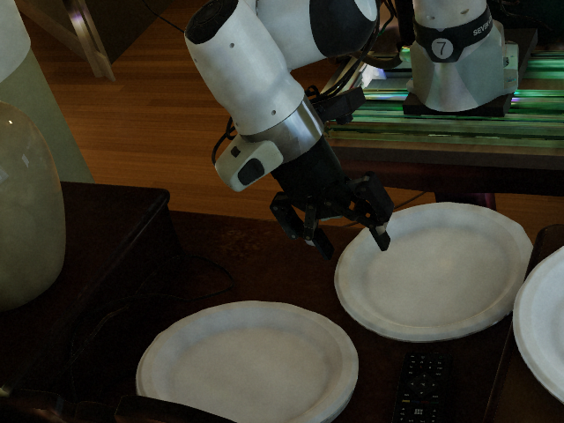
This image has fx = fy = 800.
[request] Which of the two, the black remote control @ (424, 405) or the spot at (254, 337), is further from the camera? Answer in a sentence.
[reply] Depth comparison of the black remote control @ (424, 405) and the spot at (254, 337): the farther is the spot at (254, 337).
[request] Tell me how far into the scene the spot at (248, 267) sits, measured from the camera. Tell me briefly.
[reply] The spot at (248, 267) is at a depth of 1.16m.
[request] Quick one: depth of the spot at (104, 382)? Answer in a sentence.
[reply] From where the picture was taken, the spot at (104, 382) is about 1.05m away.
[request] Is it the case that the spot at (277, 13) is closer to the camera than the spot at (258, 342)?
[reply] Yep.
